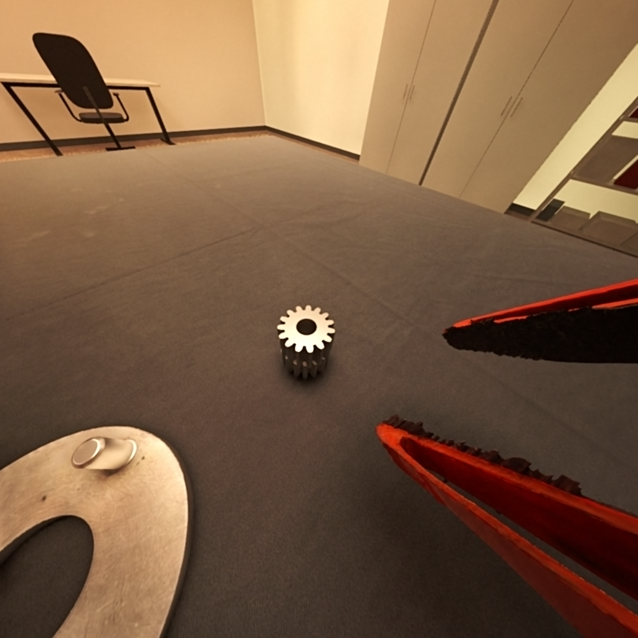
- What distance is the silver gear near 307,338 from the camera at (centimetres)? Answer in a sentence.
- It's about 14 cm away.
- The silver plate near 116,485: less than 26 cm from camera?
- Yes
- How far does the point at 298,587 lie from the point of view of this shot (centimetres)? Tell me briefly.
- Roughly 10 cm.
